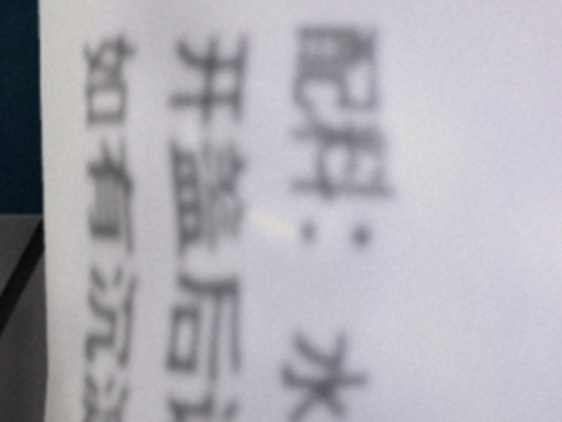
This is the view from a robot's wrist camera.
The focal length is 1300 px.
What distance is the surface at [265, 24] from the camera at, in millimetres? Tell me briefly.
Close to 84 millimeters.
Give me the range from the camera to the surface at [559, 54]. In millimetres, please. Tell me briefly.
Roughly 84 millimeters from the viewpoint.
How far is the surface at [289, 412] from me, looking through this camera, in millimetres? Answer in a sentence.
It's 83 millimeters away.
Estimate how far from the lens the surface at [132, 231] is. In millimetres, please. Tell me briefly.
Somewhere near 90 millimeters.
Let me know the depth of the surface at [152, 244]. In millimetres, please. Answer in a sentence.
It's roughly 89 millimeters from the lens.
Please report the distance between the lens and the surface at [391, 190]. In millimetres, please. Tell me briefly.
About 83 millimeters.
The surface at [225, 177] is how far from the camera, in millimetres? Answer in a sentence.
That's 85 millimeters.
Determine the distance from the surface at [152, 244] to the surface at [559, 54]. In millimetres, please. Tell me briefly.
roughly 30 millimeters
